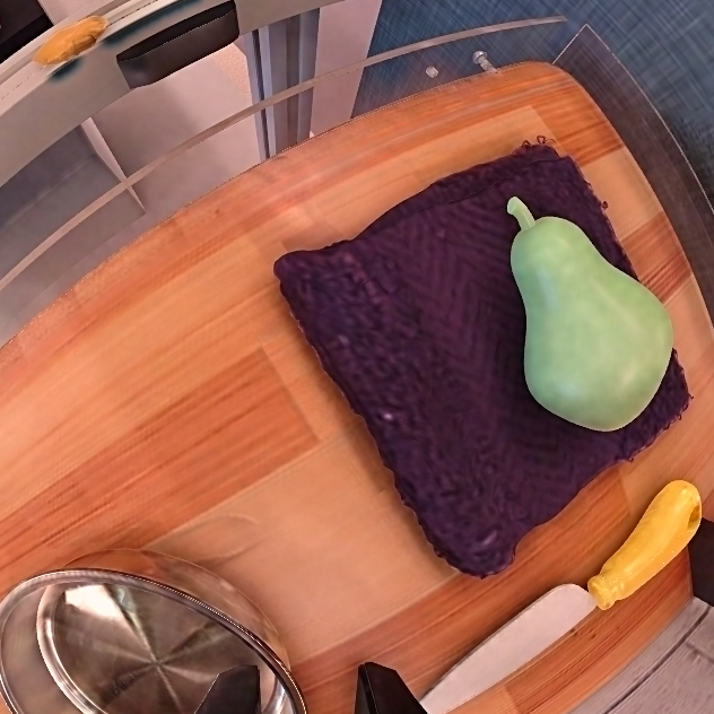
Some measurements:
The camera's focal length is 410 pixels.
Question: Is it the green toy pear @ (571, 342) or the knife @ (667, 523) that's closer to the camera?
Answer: green toy pear

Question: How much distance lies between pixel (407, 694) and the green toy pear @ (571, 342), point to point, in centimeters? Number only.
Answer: 9.2

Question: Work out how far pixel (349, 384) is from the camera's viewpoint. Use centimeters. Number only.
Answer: 10.0

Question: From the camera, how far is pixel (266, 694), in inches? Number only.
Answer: 3.9

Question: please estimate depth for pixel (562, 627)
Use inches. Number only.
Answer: 4.4

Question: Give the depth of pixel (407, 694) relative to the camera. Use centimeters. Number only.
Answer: 7.9

